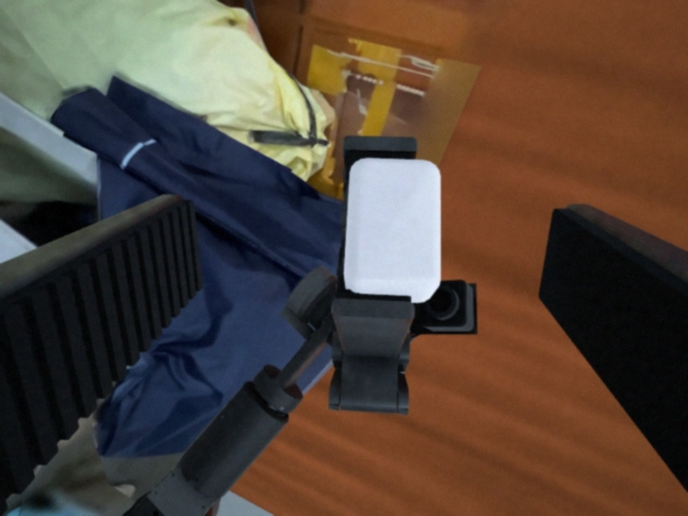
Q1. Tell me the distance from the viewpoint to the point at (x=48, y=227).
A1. Looks like 60.1 cm.

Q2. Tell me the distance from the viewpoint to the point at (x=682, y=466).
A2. Looks like 5.3 cm.

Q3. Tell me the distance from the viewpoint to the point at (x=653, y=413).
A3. Looks like 5.8 cm.

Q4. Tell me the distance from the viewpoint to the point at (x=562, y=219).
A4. Looks like 8.8 cm.

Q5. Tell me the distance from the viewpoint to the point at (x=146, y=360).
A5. Looks like 57.7 cm.

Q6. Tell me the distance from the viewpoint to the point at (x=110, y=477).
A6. Looks like 65.8 cm.

